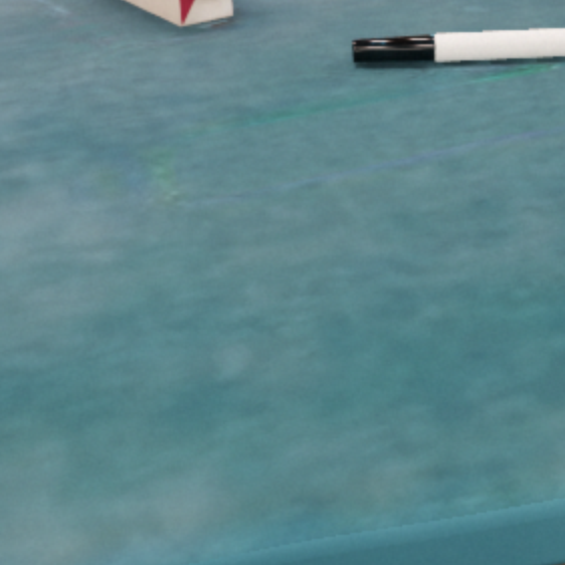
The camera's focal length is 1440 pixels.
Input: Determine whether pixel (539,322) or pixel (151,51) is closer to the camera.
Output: I'd say pixel (539,322).
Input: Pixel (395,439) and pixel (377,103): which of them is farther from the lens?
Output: I'd go with pixel (377,103).
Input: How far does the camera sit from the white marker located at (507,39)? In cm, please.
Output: Depth: 78.9 centimeters.
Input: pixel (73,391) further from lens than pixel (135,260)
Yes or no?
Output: no
